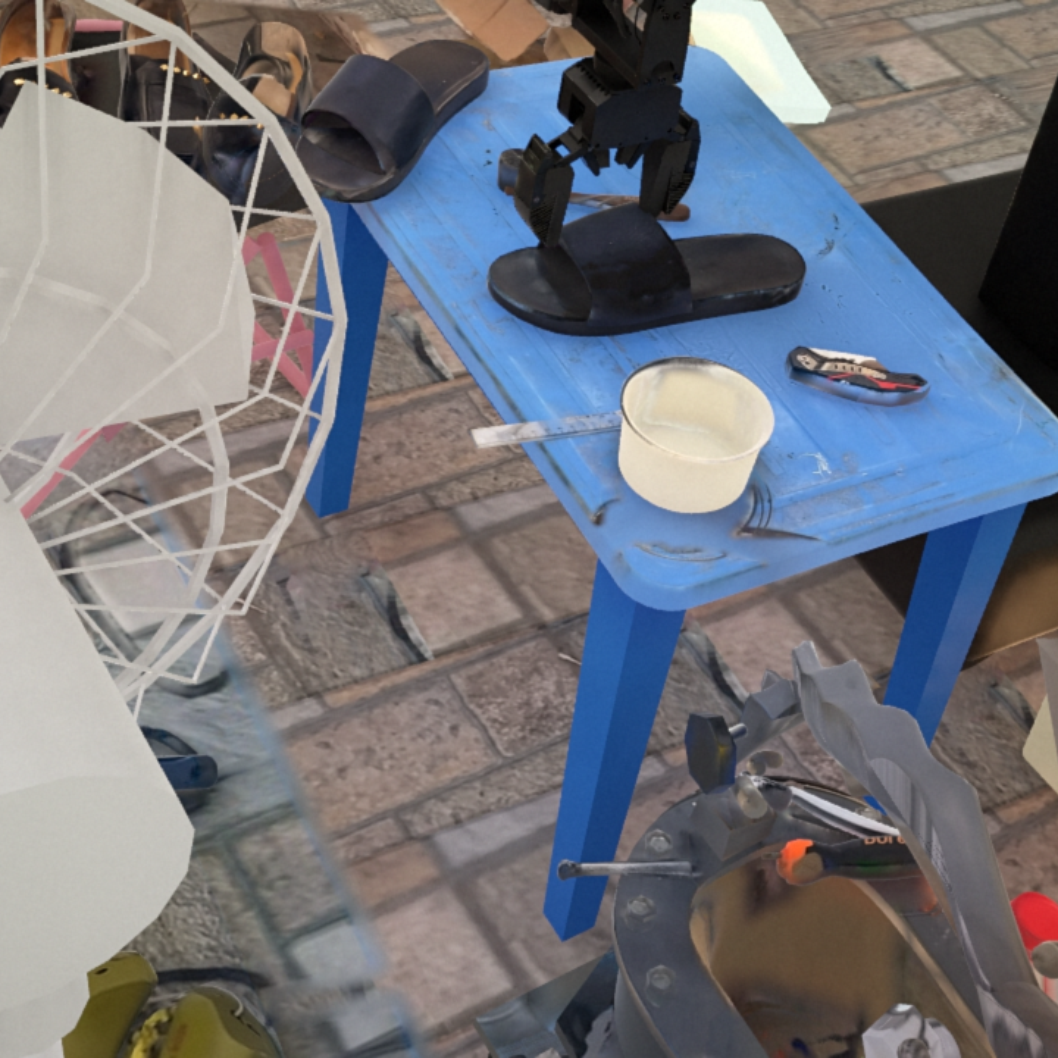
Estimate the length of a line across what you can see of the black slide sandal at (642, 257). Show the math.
True span ≈ 10.8 cm
Endpoints: (633, 201), (655, 327)
Span in the image = √((655 - 633)² + (327 - 201)²) = 128 px
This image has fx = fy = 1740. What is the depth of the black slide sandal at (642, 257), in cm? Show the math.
Distance from the camera = focal length · true span / span in the image = 1740 · 10.8 / 128 = 146.8 cm
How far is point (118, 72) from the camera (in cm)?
192.3
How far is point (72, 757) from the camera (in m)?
0.509
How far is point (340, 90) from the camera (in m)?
1.551
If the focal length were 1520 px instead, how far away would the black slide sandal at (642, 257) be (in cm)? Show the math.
Distance from the camera = focal length · true span / span in the image = 1520 · 10.8 / 128 = 128.2 cm
